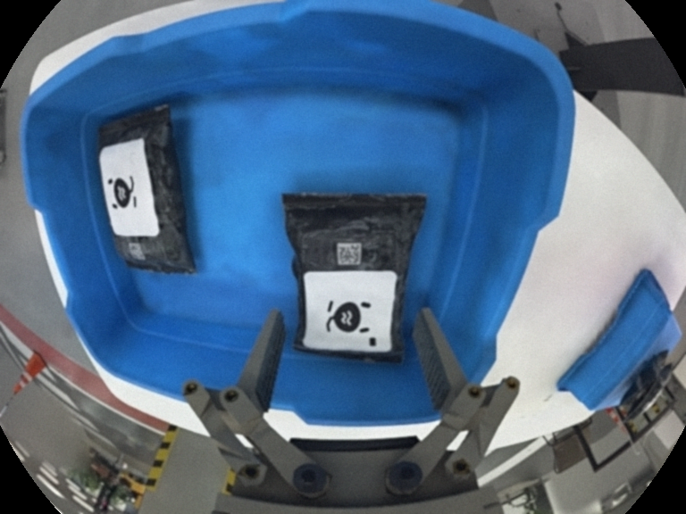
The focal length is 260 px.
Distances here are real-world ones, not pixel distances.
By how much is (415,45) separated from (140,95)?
0.525ft

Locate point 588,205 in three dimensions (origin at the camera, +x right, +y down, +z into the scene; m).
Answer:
(0.226, -0.047, 0.165)

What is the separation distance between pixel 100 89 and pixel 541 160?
23.5 centimetres

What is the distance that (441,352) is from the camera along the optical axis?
111 mm

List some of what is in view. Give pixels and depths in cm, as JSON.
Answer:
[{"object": "black packet", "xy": [372, 263], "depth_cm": 15.3}, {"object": "blue bin", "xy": [611, 373], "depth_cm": 20.5}]

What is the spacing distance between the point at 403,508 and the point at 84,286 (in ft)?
0.818

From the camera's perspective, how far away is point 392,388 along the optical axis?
180 millimetres

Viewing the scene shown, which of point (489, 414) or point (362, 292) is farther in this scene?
point (362, 292)

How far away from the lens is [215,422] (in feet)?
0.237

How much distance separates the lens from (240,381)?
0.315ft

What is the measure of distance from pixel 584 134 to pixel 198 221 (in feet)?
1.053

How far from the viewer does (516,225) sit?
110 mm

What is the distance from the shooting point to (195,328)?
207 mm

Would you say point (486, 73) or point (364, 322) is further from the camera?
point (364, 322)

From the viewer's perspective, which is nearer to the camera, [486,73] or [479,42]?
[479,42]

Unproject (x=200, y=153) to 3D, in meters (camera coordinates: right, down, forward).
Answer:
(-0.097, -0.071, 0.152)

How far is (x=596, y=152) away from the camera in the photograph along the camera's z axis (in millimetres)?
142

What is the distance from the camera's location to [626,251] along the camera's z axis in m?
0.184
